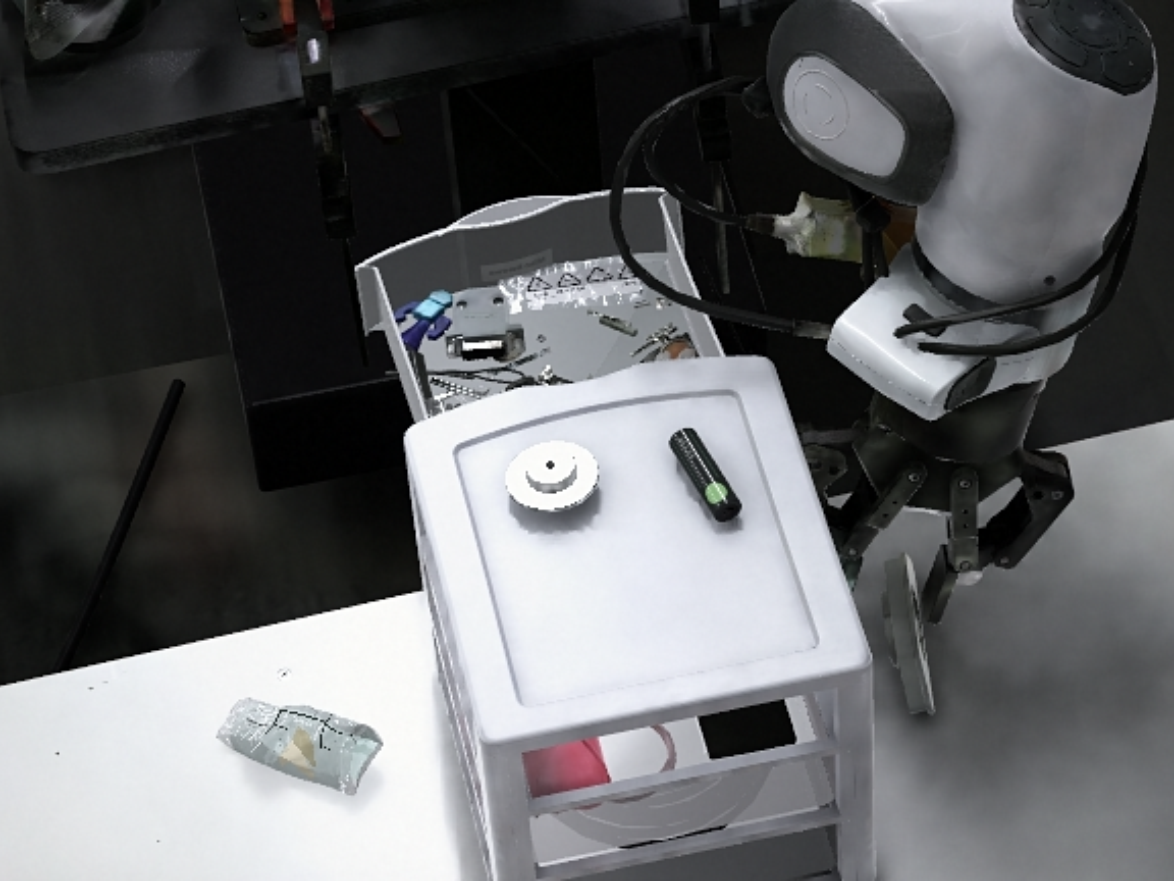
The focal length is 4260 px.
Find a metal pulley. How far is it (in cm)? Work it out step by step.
Position in the image: (549, 488)
Edge pixels: (505, 477), (598, 477)
Apparent size = 598 − 505 = 93 px
True size ≈ 4.4 cm
Distance from the camera = focal length × true size ÷ apparent size = 4260 × 4.4 ÷ 93 = 201.5 cm
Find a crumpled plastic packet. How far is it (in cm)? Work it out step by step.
Position in the image: (268, 735)
Edge pixels: (288, 774), (311, 705)
Apparent size = √((311 − 288)² + (774 − 705)²) = 73 px
True size ≈ 3.6 cm
Distance from the camera = focal length × true size ÷ apparent size = 4260 × 3.6 ÷ 73 = 210.1 cm
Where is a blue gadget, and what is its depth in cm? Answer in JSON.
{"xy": [435, 302], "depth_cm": 213.5}
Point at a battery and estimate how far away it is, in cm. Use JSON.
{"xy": [687, 455], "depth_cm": 197.3}
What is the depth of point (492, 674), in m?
1.915
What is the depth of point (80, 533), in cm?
324.3
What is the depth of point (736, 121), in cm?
346.6
